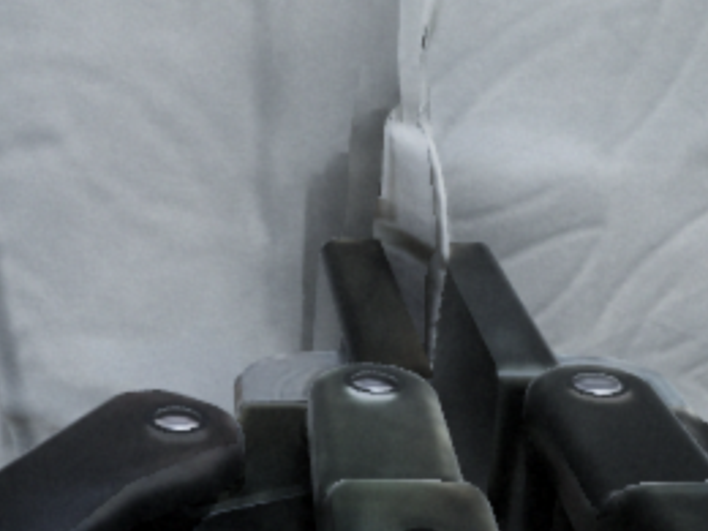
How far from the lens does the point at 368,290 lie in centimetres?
15.1

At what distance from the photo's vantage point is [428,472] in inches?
4.34

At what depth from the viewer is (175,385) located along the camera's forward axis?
0.203 metres

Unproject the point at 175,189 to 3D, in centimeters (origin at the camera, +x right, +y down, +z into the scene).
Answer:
(-2.5, -1.1, 19.2)

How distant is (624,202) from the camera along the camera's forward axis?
0.179m

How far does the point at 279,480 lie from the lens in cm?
12.0

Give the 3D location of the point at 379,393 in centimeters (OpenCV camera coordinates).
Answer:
(0.2, 1.1, 12.2)

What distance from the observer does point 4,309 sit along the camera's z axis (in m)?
0.197

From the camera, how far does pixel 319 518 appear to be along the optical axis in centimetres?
10.6

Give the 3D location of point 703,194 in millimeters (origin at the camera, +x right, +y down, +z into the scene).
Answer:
(43, -9, 183)

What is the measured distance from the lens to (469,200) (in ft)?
0.560

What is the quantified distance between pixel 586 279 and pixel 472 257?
0.026m

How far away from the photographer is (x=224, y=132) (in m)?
0.189

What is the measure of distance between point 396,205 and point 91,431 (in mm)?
60
